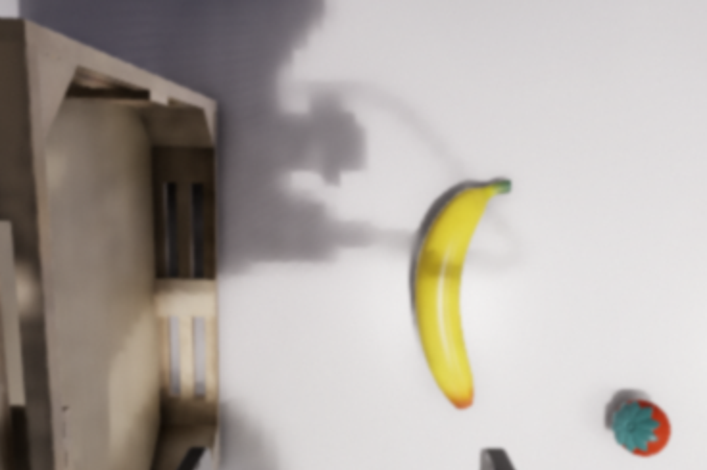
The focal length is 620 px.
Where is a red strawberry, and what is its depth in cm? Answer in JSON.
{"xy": [633, 432], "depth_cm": 49.0}
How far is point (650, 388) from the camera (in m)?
0.522
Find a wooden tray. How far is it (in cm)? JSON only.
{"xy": [70, 346], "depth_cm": 34.5}
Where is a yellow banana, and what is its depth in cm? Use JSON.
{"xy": [450, 244], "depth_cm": 45.8}
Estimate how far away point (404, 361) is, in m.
0.515
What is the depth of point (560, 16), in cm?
46.3
